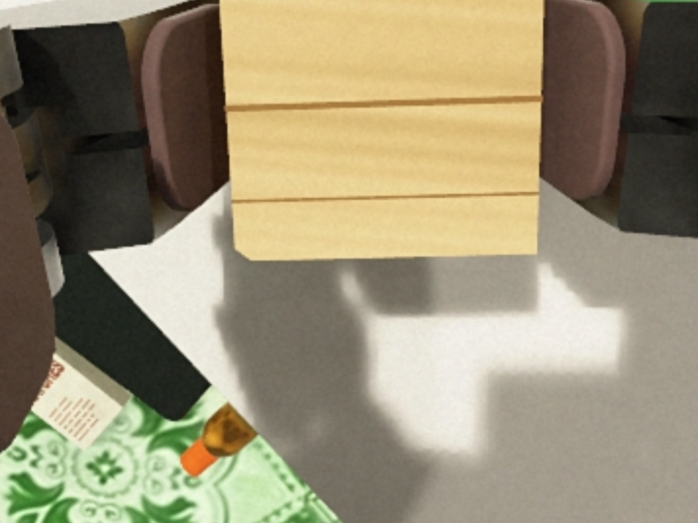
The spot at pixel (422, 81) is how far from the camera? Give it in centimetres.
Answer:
11.1 cm
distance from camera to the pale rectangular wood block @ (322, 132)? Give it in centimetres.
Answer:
11.3 cm
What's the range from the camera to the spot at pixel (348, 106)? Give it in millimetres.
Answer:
112 mm
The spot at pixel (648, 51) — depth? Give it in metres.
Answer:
0.100 m
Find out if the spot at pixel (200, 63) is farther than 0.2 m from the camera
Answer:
no
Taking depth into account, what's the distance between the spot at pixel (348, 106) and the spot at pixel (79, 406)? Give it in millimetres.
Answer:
554 mm
